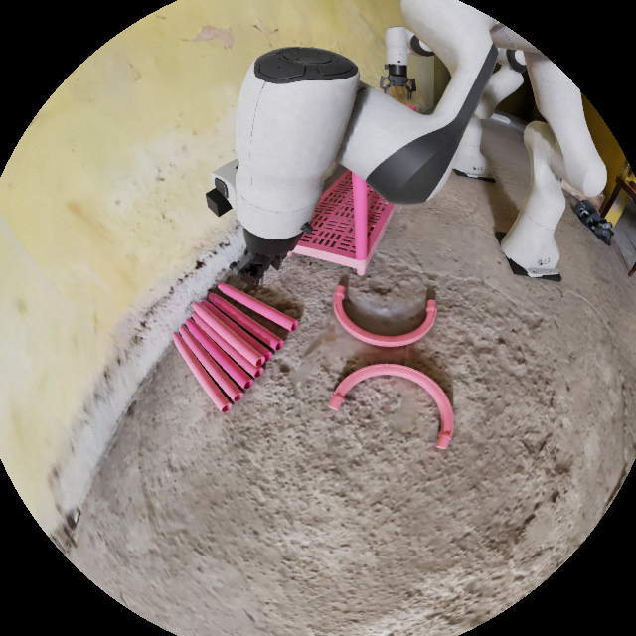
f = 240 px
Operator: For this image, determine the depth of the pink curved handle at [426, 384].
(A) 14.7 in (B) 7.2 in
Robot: A
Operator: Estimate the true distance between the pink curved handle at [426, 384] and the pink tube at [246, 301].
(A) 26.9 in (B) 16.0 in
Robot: B
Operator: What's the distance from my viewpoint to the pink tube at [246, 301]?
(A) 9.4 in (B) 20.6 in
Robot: B
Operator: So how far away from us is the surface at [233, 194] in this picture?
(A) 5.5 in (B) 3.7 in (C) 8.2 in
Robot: C
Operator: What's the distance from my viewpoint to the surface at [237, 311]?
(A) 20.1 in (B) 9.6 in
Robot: A
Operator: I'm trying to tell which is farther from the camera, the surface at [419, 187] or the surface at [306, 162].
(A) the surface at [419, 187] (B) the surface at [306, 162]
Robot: A
